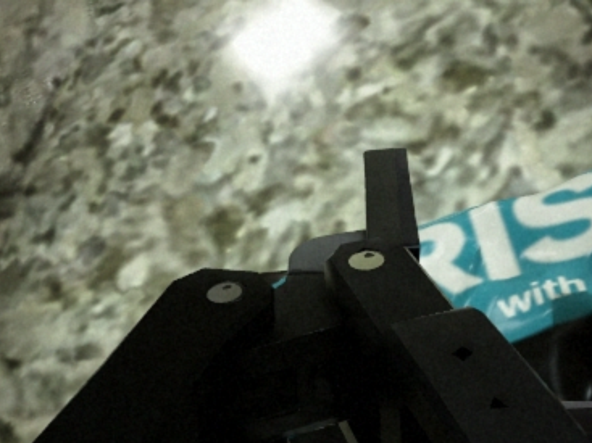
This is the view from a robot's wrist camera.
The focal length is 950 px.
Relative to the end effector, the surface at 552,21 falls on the right.
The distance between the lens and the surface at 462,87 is 13 in.
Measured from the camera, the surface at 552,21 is 13 in away.
